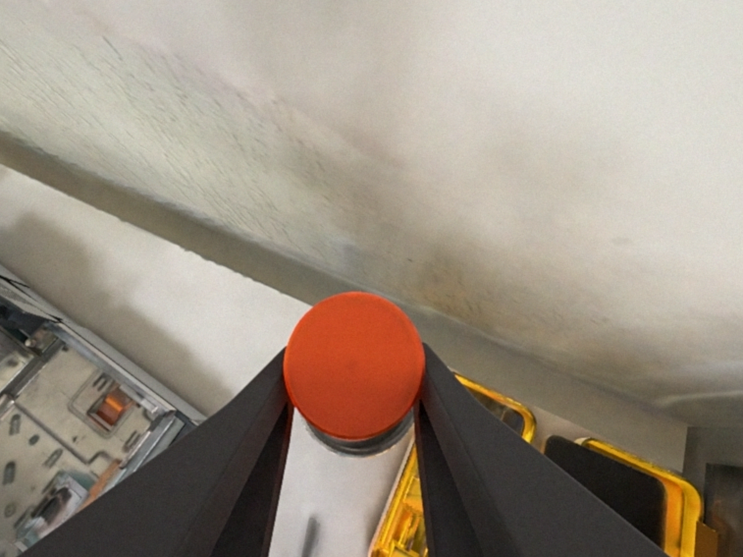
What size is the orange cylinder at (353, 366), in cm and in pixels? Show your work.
True span ≈ 3.3 cm
Edge pixels: (321, 432), (387, 299)
Span in the image = √((387 - 321)² + (432 - 299)²) = 148 px
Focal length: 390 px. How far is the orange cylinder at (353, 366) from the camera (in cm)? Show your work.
Depth = focal length · true span / span in the image = 390 · 3.3 / 148 = 8.7 cm
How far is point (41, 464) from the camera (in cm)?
25.2
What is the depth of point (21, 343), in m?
0.281
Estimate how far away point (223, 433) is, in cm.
6.6
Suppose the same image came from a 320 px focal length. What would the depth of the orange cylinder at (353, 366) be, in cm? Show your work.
Depth = focal length · true span / span in the image = 320 · 3.3 / 148 = 7.1 cm
